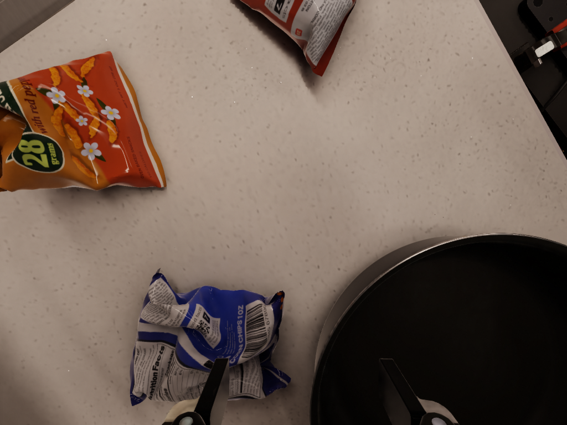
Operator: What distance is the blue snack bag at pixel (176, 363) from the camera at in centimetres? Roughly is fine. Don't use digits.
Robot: twenty-one centimetres
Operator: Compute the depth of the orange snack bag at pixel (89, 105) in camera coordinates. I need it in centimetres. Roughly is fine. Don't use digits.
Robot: twenty centimetres
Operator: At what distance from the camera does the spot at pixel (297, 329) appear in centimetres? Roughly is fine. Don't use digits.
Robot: twenty-six centimetres
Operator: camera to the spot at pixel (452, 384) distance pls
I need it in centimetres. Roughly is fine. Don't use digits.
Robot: twenty-six centimetres
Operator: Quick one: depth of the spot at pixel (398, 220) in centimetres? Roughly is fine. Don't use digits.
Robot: twenty-five centimetres
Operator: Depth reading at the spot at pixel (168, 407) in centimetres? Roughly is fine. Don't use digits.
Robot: twenty-seven centimetres
